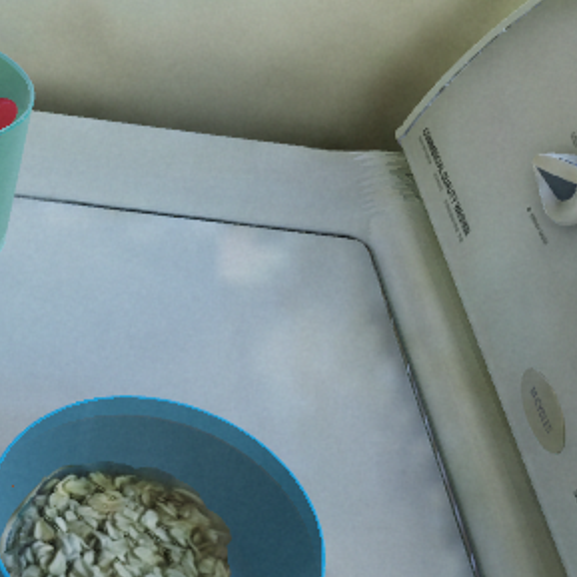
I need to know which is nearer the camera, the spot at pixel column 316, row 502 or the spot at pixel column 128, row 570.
The spot at pixel column 128, row 570.

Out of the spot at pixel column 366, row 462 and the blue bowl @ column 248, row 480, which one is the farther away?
The spot at pixel column 366, row 462.

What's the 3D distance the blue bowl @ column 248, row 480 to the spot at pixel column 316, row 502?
2.8 inches.

